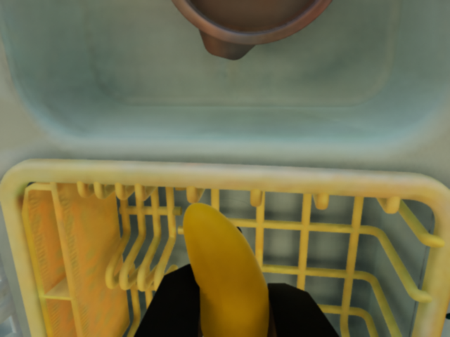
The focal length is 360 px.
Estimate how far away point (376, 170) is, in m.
0.132
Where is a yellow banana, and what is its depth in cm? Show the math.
Location: (231, 277)
Edges: (194, 276), (259, 264)
Apparent size = sqrt((259 - 194)**2 + (276 - 264)**2) = 66 px
True size ~ 1.9 cm
Depth = focal length * true size / apparent size = 360 * 1.9 / 66 = 10.4 cm
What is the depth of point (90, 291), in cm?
17.5
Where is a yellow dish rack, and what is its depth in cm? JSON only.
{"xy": [54, 240], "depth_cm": 16.9}
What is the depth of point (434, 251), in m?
0.134
